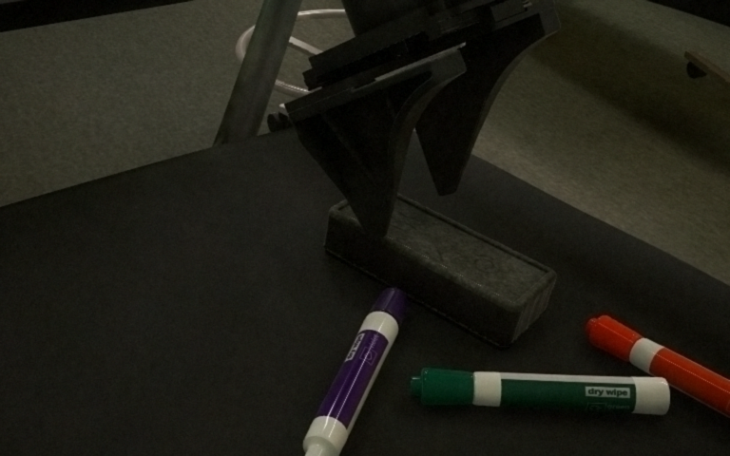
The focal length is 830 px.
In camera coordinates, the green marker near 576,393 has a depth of 39 centimeters.
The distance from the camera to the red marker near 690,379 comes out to 40 centimeters.
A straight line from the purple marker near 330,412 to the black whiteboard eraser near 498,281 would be 12 centimeters long.
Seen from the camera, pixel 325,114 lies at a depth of 41 centimeters.
